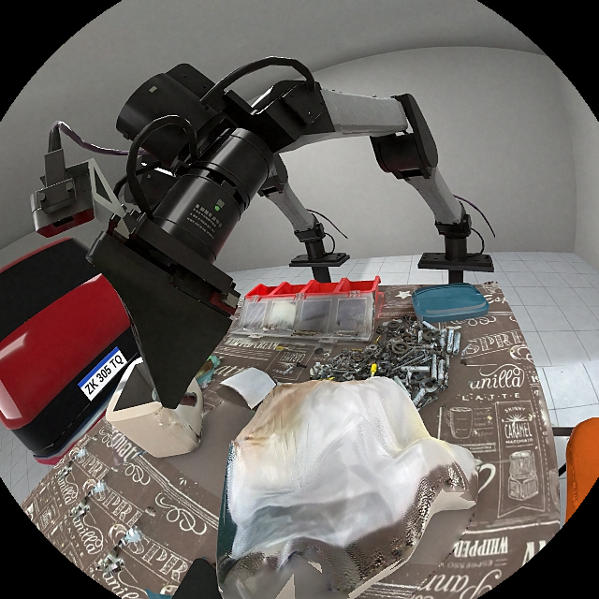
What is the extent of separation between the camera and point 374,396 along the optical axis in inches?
7.50

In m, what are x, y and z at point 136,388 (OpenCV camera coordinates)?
(-0.246, 0.135, 0.286)

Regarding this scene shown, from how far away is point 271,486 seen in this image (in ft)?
0.50

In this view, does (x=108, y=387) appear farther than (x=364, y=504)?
Yes

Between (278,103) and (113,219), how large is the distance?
13.9 cm

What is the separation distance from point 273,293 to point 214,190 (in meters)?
0.41

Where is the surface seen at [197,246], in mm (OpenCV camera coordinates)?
(-62, -32, 133)

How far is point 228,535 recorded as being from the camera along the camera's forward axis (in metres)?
0.12

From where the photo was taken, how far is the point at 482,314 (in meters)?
0.34

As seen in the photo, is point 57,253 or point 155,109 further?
point 57,253

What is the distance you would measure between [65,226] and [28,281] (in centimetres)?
185.7

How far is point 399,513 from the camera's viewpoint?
112mm

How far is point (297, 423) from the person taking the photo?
0.19 meters

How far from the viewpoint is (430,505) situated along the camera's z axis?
0.11m

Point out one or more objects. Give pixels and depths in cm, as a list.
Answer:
- white curved sheet [253,377]: 37.3 cm
- red organizer box [317,308]: 47.1 cm
- plastic bag [330,474]: 14.5 cm

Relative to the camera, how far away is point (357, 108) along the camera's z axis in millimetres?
206

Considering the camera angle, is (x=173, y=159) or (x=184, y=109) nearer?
(x=184, y=109)
